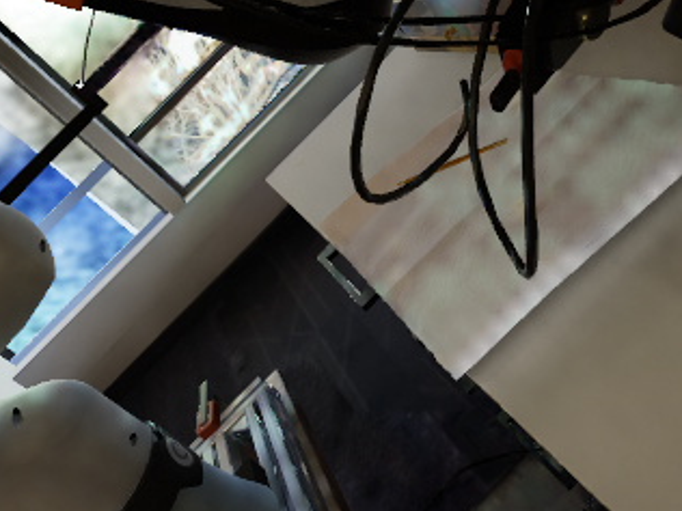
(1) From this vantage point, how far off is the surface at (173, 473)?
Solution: 52.9 centimetres.
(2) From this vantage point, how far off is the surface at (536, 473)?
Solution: 139.0 centimetres.
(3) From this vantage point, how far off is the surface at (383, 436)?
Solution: 179.6 centimetres.
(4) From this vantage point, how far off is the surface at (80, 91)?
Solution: 118.2 centimetres.
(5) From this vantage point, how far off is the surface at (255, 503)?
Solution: 58.3 centimetres.
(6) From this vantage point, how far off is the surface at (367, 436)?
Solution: 183.9 centimetres.
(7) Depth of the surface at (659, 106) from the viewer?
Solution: 48.1 centimetres.
